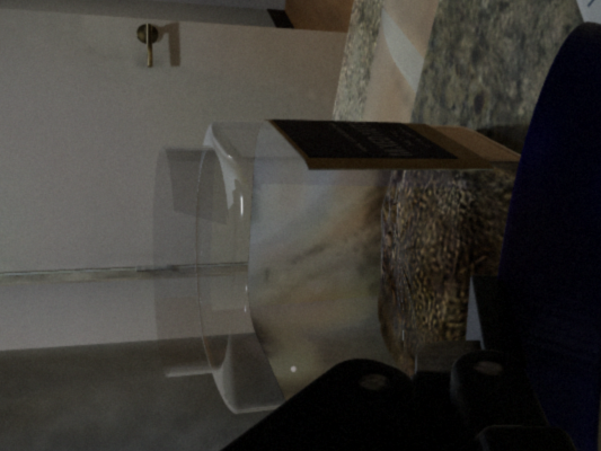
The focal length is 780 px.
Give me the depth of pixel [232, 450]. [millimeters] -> 103 mm
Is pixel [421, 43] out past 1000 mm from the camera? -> Nope
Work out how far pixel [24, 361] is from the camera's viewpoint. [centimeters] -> 45.1 cm
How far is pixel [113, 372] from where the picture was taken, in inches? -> 17.6 in
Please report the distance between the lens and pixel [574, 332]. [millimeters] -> 154 mm
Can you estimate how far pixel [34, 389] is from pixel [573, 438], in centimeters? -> 32.7 cm
